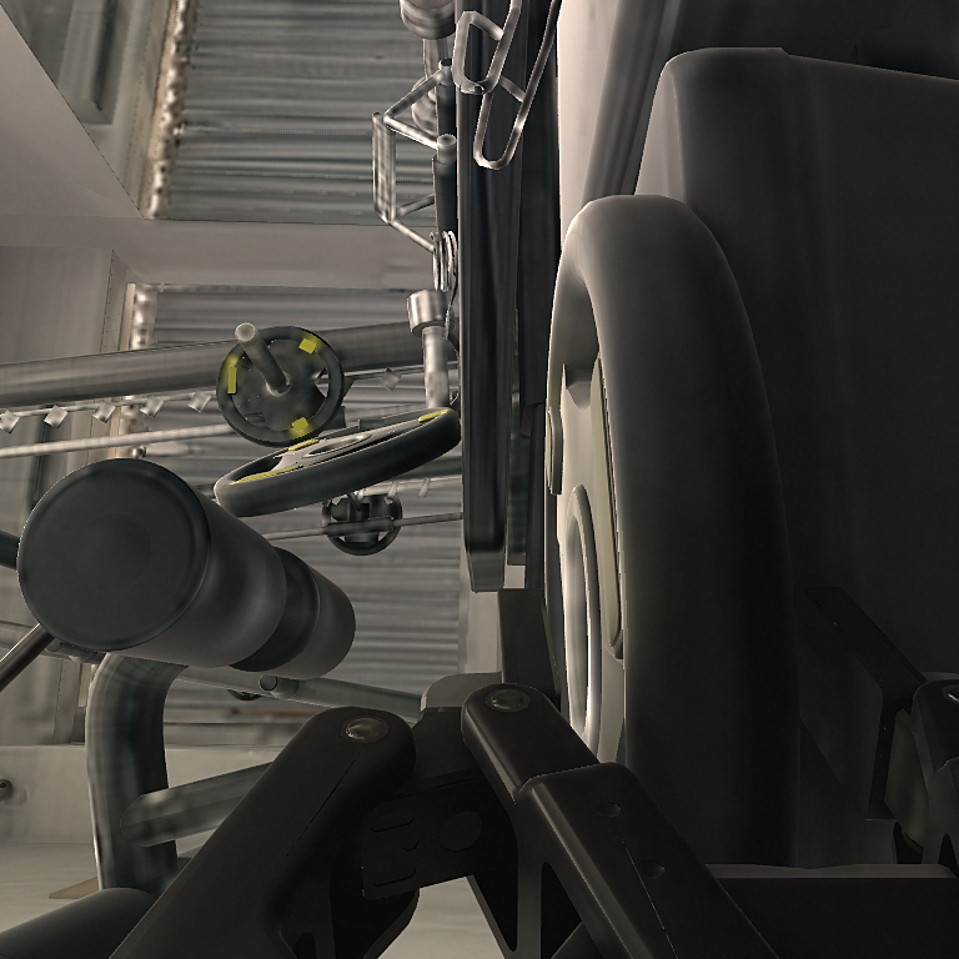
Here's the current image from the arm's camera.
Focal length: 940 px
What distance is the silver spring barbell clip near 486,88 from the camera at? -> about 28.1 cm
Right or left: which way to slide the gripper toward the silver spring barbell clip near 486,88? -> left
Needed: the hand-frame displacement taking the fingertips to point 709,221. -> 1.7 cm to the right, then 7.0 cm up, then 5.6 cm forward
Using the camera on the wrist, should the hand be nudged up or down to point right at the silver spring barbell clip near 486,88? -> up
What move in the plane perpendicular to the gripper's axis makes the tool tip face point 586,342 head-on? -> 0.1 cm to the left, then 3.4 cm up
